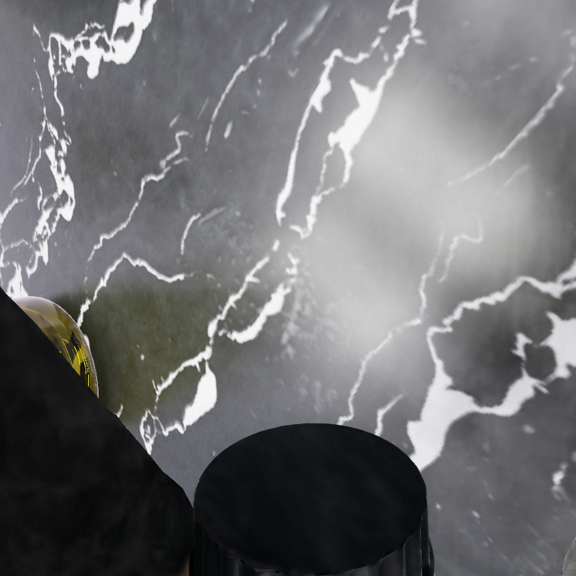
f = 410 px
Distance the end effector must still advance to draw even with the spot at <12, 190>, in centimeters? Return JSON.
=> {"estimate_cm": 13.1}
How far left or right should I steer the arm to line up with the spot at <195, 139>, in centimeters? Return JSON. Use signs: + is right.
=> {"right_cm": -4.7}
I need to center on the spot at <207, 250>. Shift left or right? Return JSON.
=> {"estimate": "left"}
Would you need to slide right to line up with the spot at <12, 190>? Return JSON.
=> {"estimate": false}
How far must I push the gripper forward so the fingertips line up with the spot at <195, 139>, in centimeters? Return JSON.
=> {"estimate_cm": 6.4}
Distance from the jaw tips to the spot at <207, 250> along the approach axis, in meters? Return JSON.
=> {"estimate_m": 0.068}
